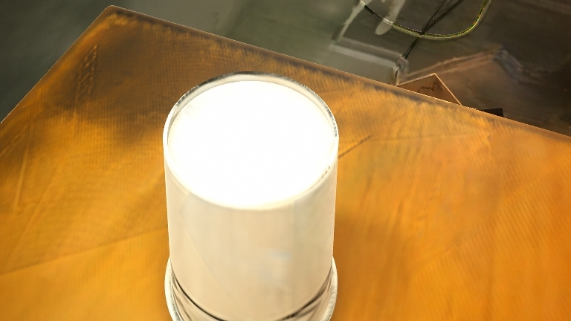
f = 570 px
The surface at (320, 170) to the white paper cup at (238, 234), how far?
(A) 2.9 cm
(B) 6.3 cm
A
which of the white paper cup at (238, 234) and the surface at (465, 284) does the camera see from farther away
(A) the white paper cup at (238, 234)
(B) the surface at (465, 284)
B
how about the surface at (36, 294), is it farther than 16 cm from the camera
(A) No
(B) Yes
B
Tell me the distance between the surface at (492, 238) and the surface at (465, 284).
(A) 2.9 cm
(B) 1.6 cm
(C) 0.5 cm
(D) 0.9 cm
A
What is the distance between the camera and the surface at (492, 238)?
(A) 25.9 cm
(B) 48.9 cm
A
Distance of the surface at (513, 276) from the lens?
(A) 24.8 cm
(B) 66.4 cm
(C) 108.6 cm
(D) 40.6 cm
A
